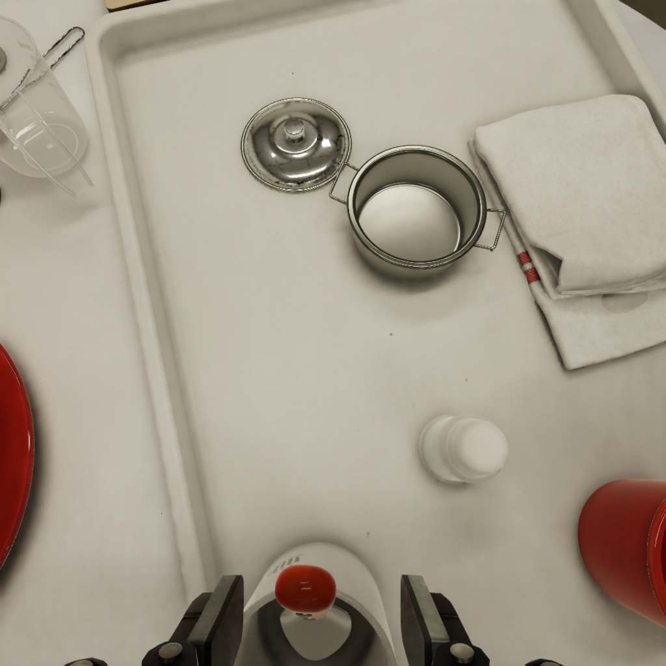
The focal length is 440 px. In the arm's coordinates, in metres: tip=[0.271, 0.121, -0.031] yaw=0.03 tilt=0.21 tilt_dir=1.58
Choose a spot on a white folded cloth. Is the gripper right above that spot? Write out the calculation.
White folded cloth: at (580, 157)
Where the gripper would land: (321, 584)
Gap right in the image ≈ 0.201 m
Gap up in the image ≈ 0.275 m
Image right, in the arm's axes = (cos(yaw), sin(yaw)) = (cos(0.03), sin(0.03)) = (1.000, 0.030)
Image up, in the arm's axes = (-sin(yaw), cos(yaw)) = (-0.030, 1.000)
Move = gap right × image right + gap up × image up = 0.201 × (1.000, 0.030) + 0.275 × (-0.030, 1.000) = (0.193, 0.281) m
Goal = tip + move = (0.271, 0.121) + (0.193, 0.281) = (0.464, 0.402) m
Length of the move = √(0.193² + 0.281²) = 0.341 m
Lined up (within 0.02 m)? 0.341 ≥ 0.02, so no
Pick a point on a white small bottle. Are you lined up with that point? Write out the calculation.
White small bottle: at (445, 440)
Where the gripper would land: (321, 584)
Gap right in the image ≈ 0.070 m
Gap up in the image ≈ 0.055 m
Image right, in the arm's axes = (cos(yaw), sin(yaw)) = (cos(0.03), sin(0.03)) = (1.000, 0.030)
Image up, in the arm's axes = (-sin(yaw), cos(yaw)) = (-0.030, 1.000)
Move = gap right × image right + gap up × image up = 0.070 × (1.000, 0.030) + 0.055 × (-0.030, 1.000) = (0.068, 0.057) m
Goal = tip + move = (0.271, 0.121) + (0.068, 0.057) = (0.339, 0.178) m
Length of the move = √(0.068² + 0.057²) = 0.089 m
Lined up (within 0.02 m)? 0.089 ≥ 0.02, so no
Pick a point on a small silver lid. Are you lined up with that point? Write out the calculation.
Small silver lid: at (287, 142)
Where the gripper would land: (321, 584)
Gap right in the image ≈ -0.033 m
Gap up in the image ≈ 0.292 m
Image right, in the arm's axes = (cos(yaw), sin(yaw)) = (cos(0.03), sin(0.03)) = (1.000, 0.030)
Image up, in the arm's axes = (-sin(yaw), cos(yaw)) = (-0.030, 1.000)
Move = gap right × image right + gap up × image up = -0.033 × (1.000, 0.030) + 0.292 × (-0.030, 1.000) = (-0.042, 0.291) m
Goal = tip + move = (0.271, 0.121) + (-0.042, 0.291) = (0.229, 0.412) m
Length of the move = √((-0.042)² + 0.291²) = 0.294 m
Lined up (within 0.02 m)? 0.294 ≥ 0.02, so no
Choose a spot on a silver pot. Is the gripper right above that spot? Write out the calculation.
Silver pot: at (395, 216)
Where the gripper would land: (321, 584)
Gap right in the image ≈ 0.055 m
Gap up in the image ≈ 0.230 m
Image right, in the arm's axes = (cos(yaw), sin(yaw)) = (cos(0.03), sin(0.03)) = (1.000, 0.030)
Image up, in the arm's axes = (-sin(yaw), cos(yaw)) = (-0.030, 1.000)
Move = gap right × image right + gap up × image up = 0.055 × (1.000, 0.030) + 0.230 × (-0.030, 1.000) = (0.048, 0.232) m
Goal = tip + move = (0.271, 0.121) + (0.048, 0.232) = (0.319, 0.353) m
Length of the move = √(0.048² + 0.232²) = 0.237 m
Lined up (within 0.02 m)? 0.237 ≥ 0.02, so no
